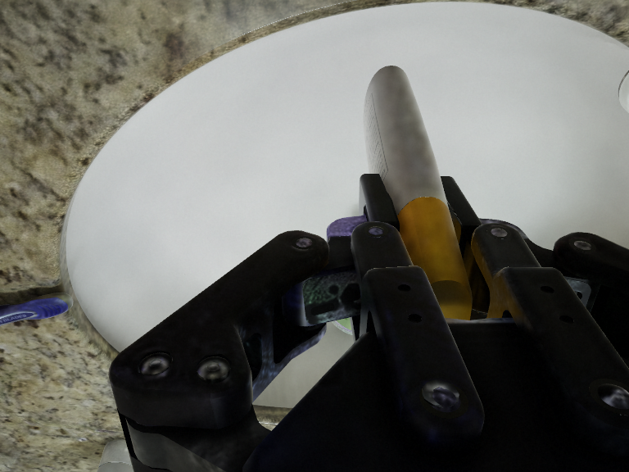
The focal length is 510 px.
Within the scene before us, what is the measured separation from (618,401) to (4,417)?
0.503 meters

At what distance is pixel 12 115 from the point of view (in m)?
0.262

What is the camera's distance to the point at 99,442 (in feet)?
1.553

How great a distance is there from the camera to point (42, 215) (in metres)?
0.303

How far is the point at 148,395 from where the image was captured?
3.17 inches

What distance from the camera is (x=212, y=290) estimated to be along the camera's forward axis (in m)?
0.103

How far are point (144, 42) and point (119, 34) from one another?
0.012 meters

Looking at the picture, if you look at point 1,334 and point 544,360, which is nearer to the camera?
point 544,360

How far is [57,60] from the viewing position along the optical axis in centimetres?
24.4

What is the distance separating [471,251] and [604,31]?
0.179 meters

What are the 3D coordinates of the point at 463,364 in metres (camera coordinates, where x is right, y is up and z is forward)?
(0.024, -0.020, 0.081)

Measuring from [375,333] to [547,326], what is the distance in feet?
0.098

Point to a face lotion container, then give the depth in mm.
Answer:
(396, 102), 175 mm

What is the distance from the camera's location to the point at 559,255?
12.1 centimetres

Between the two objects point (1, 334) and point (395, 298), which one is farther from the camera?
point (1, 334)

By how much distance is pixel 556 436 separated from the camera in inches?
2.98

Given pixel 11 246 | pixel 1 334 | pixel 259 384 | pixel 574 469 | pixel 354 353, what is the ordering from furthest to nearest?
1. pixel 1 334
2. pixel 11 246
3. pixel 259 384
4. pixel 354 353
5. pixel 574 469

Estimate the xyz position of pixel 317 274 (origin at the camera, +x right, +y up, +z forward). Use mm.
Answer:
(1, -9, 120)

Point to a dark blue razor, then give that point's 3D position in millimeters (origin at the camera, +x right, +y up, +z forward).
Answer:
(33,308), at (-185, -48, 335)
